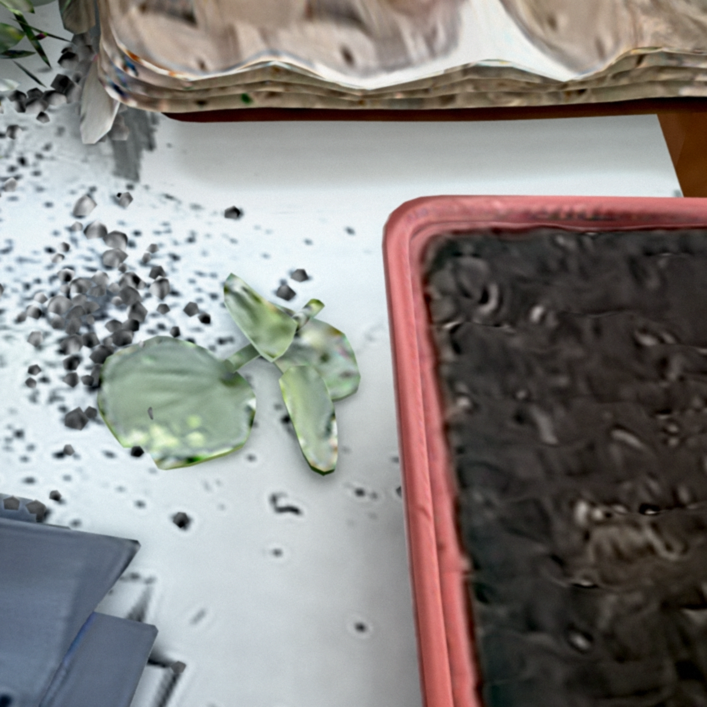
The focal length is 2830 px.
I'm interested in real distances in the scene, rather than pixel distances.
Point (135, 72) and point (505, 449) sit about 18.9 cm from each other.
Between point (299, 327) and point (505, 449), the one lying at greater depth is point (299, 327).
The distance from point (504, 83) to point (299, 327) is 9.7 cm.
Straight-line distance, point (557, 277) to point (225, 442): 11.1 cm.
